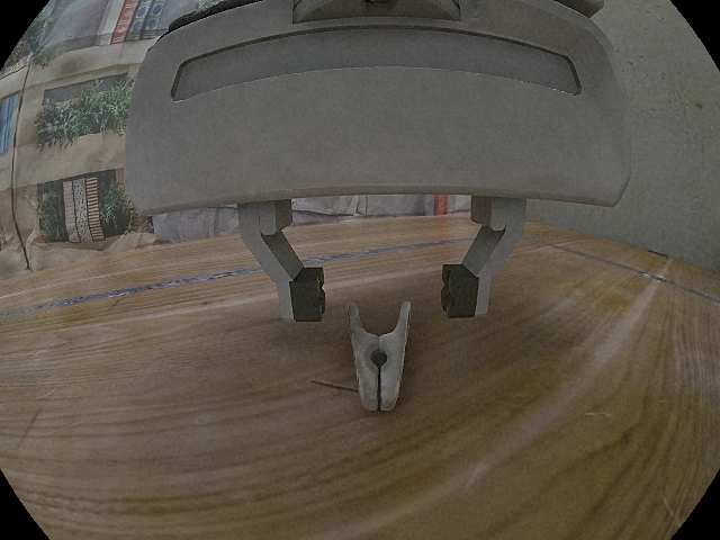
Operator: Which one is farther, camera-wise: the point at column 424, row 46 or the point at column 514, row 323?
Robot: When the point at column 424, row 46 and the point at column 514, row 323 are compared by camera distance, the farther is the point at column 514, row 323.
Operator: Which one is farther, camera-wise: the gray clothespin at column 386, row 366 or the point at column 306, row 210?
Robot: When the gray clothespin at column 386, row 366 and the point at column 306, row 210 are compared by camera distance, the farther is the point at column 306, row 210.
Operator: Which one is farther, camera-wise: the point at column 145, row 65 or the point at column 407, row 360?
Robot: When the point at column 145, row 65 and the point at column 407, row 360 are compared by camera distance, the farther is the point at column 407, row 360.
